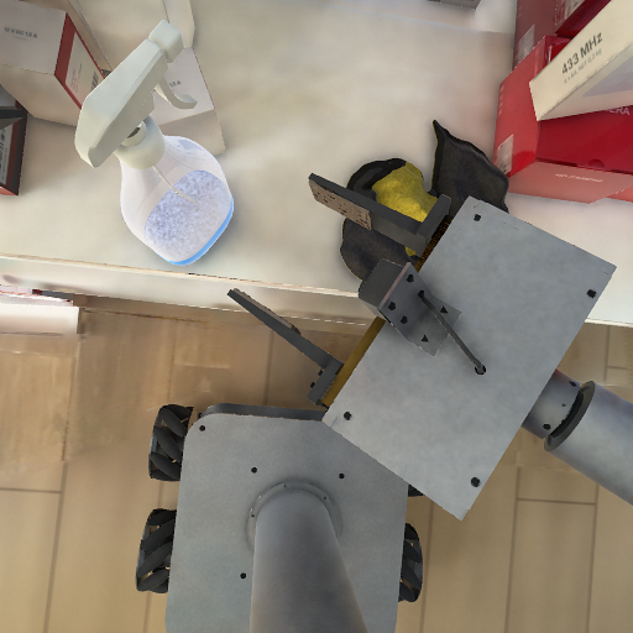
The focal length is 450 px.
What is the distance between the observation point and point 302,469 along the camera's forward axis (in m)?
0.969

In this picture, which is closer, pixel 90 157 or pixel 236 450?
pixel 90 157

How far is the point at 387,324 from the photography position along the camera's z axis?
244mm

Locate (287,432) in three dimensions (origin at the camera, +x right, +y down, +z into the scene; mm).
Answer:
(-62, 246, 968)

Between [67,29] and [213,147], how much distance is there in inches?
5.82

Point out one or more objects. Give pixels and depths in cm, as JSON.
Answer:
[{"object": "clear spray bottle", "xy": [189, 220], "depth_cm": 36.0}]

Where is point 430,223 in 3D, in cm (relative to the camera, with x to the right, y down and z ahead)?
(6.4, -5.2, 25.5)

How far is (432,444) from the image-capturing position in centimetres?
22.6

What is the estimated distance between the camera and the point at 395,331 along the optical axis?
24.2 cm

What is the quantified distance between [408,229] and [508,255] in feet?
0.185

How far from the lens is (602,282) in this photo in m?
0.227

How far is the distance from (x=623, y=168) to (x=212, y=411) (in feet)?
3.038

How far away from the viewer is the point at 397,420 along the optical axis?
0.759 ft

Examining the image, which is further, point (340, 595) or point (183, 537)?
point (183, 537)

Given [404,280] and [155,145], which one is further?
[155,145]

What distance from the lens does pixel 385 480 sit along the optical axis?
987 millimetres

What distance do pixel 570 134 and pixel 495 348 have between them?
1.020 feet

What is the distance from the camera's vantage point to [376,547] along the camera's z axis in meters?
0.980
